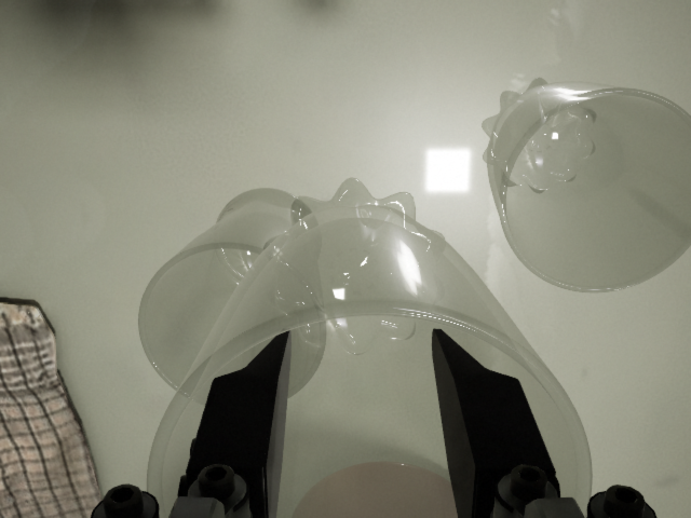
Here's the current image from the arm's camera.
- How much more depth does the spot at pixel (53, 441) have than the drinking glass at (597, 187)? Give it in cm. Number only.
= 10.0
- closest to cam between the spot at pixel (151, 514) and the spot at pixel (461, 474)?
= spot at pixel (151, 514)
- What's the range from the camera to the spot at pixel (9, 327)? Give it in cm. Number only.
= 39.1
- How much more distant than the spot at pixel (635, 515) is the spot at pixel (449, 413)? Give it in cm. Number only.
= 4.2
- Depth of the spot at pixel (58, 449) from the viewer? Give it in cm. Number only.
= 42.1
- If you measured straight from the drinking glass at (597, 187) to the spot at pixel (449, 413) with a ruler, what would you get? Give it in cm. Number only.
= 21.4
